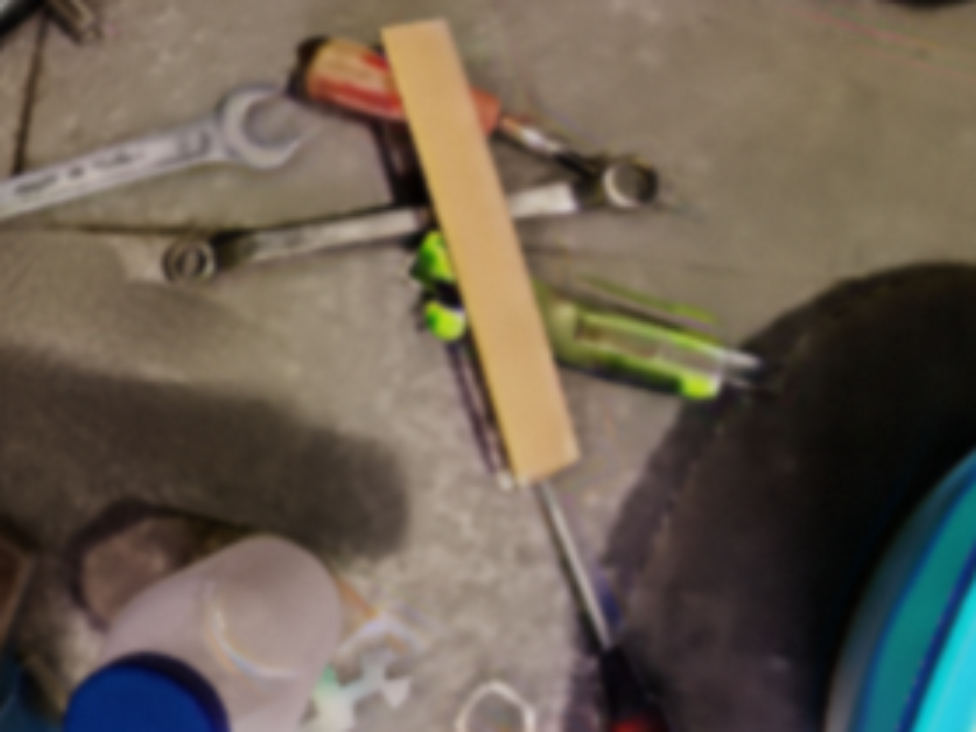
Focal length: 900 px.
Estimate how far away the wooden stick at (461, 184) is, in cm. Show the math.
Actual size ≈ 19.4 cm
Opposite edges: (414, 24), (549, 476)
Size in the image = sqrt((549 - 414)^2 + (476 - 24)^2) = 472 px
Depth = focal length * actual size / size in the image = 900 * 19.4 / 472 = 37.0 cm
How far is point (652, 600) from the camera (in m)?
0.370
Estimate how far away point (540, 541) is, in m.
0.374
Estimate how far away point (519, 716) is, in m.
0.370
